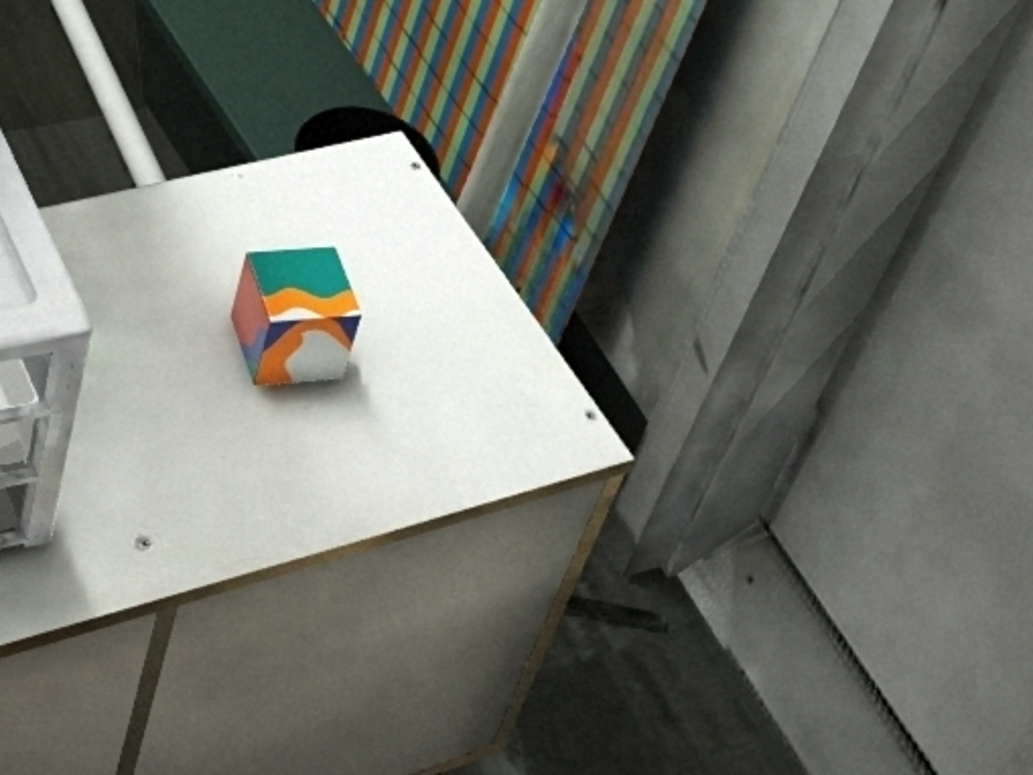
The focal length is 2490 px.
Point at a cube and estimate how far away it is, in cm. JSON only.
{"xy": [297, 339], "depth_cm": 144.9}
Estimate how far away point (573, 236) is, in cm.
241.1
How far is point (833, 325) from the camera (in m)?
2.295
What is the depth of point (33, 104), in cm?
285.6
